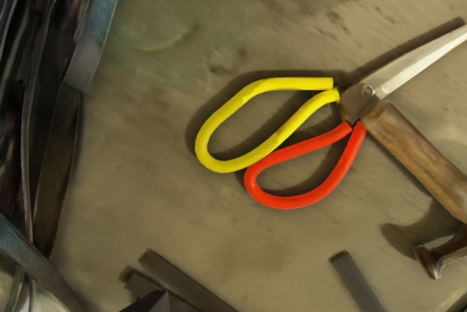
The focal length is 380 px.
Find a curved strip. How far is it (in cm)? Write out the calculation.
Location: (39, 264)
Opposite edges: (35, 281), (52, 264)
Apparent size = sqrt((52 - 35)**2 + (281 - 264)**2) = 24 px
True size ~ 1.9 cm
Distance from the camera = focal length * true size / apparent size = 380 * 1.9 / 24 = 30.1 cm
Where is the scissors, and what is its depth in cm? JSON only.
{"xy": [374, 86], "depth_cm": 27.8}
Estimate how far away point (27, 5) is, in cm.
25.5
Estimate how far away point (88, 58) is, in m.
0.25
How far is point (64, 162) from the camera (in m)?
0.29
